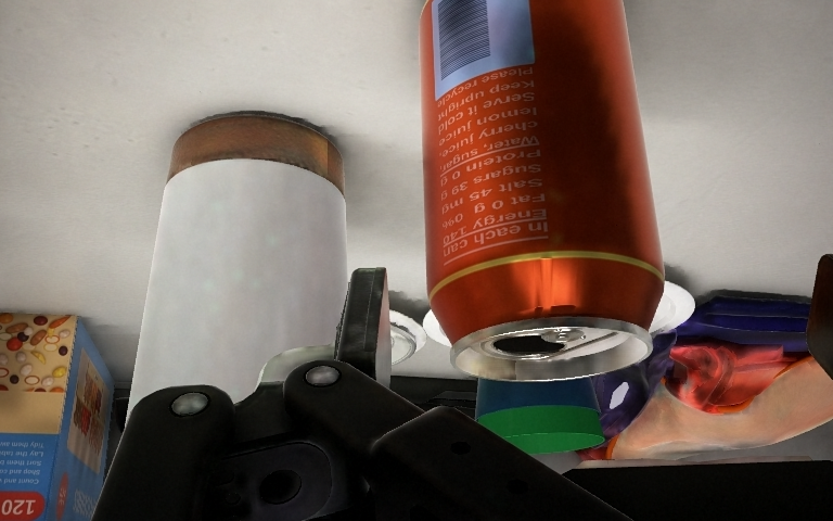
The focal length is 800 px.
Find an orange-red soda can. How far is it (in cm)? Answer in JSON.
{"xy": [538, 165], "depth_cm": 20.4}
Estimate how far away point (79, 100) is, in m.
0.314
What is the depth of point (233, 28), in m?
0.276
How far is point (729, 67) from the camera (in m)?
0.304
